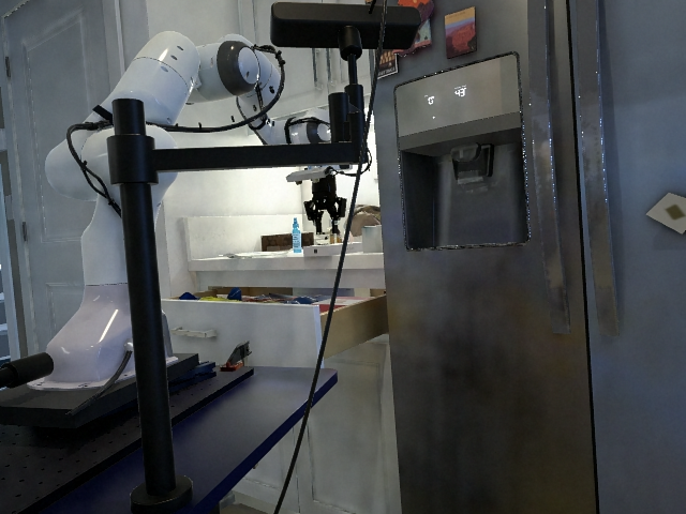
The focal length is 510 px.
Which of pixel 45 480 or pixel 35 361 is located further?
pixel 35 361

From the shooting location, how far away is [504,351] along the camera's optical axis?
1057 millimetres

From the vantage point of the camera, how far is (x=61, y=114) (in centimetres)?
209.1

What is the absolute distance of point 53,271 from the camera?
7.371ft

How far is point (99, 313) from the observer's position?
30.27 inches

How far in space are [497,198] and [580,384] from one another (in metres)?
0.454

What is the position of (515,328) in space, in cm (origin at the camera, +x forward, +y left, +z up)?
(104.1, -35.3, -14.6)

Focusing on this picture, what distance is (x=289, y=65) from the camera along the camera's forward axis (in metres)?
1.893

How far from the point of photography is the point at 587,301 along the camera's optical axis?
0.969 metres

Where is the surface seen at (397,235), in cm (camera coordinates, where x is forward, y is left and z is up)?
(120.2, -12.8, 5.2)

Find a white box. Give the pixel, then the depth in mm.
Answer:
(309, 252), 1466 mm

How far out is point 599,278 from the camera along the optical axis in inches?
36.21

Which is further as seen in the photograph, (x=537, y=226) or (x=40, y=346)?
(x=40, y=346)

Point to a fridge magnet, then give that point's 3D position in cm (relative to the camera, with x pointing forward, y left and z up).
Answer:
(671, 210), at (85.5, -55.3, 7.8)

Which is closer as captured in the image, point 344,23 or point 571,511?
point 344,23

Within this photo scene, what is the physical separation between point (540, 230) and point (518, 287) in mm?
135

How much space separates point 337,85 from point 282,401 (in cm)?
128.3

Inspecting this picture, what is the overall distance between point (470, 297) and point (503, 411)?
248mm

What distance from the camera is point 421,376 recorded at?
118.4 centimetres
